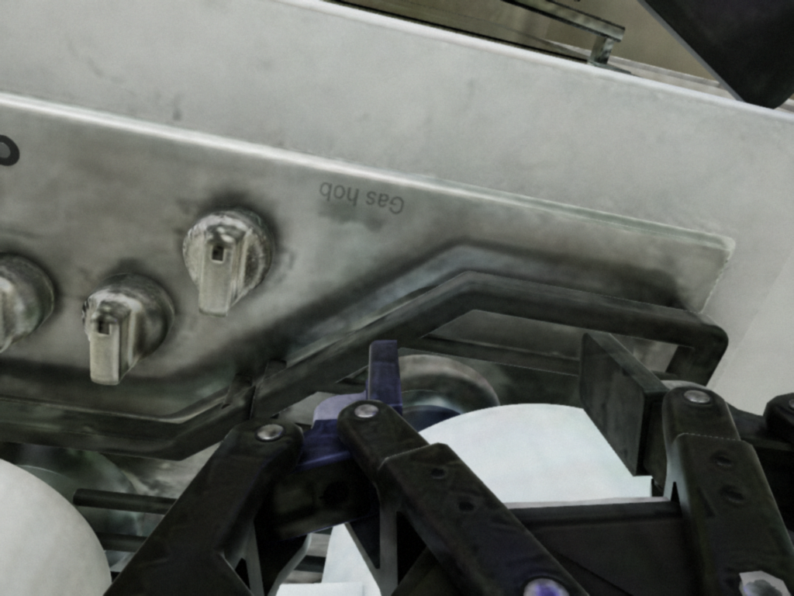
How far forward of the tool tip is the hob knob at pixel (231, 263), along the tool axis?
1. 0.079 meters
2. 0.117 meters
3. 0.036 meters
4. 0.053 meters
2
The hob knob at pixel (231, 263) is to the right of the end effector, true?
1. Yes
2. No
2
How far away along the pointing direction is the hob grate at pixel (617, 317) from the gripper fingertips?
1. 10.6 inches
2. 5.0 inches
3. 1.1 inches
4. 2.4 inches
2
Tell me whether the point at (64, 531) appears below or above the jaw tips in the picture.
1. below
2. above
1
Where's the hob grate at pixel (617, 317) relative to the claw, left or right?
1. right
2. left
1
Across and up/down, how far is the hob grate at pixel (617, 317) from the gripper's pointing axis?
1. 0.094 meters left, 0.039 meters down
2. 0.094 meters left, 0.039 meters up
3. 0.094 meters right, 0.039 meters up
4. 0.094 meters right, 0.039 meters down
4
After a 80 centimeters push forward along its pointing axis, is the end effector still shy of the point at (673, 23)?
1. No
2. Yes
1
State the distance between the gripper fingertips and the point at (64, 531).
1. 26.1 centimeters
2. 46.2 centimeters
1
